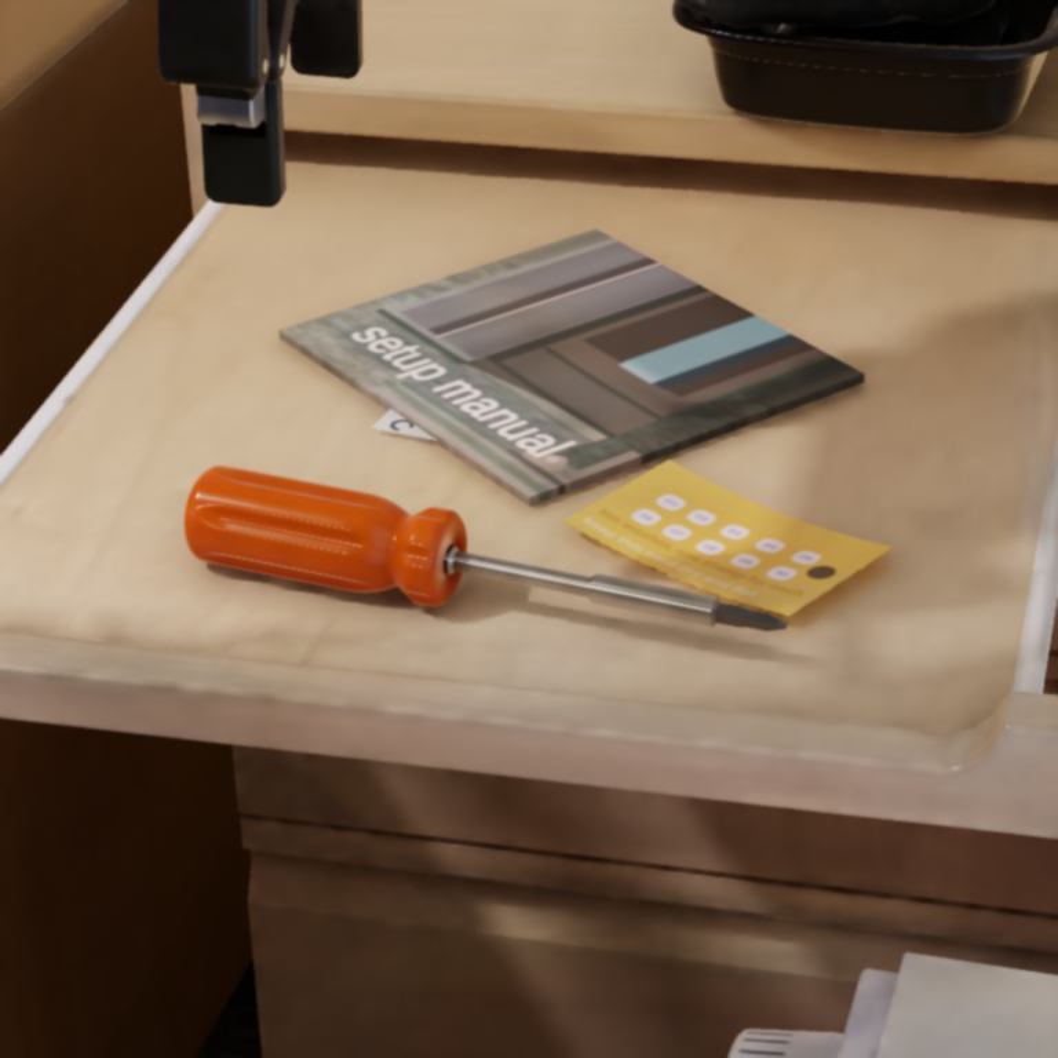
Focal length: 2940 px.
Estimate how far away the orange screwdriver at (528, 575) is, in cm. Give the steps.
Real size ~ 18.8 cm
Edges: (186, 507), (786, 627)
Size in pixels = sqrt((786 - 186)**2 + (627 - 507)**2) = 612 px
Depth = focal length * real size / size in pixels = 2940 * 18.8 / 612 = 90.3 cm
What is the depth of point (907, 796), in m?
0.810
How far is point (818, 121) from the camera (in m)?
1.113
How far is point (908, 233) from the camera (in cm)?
111.7
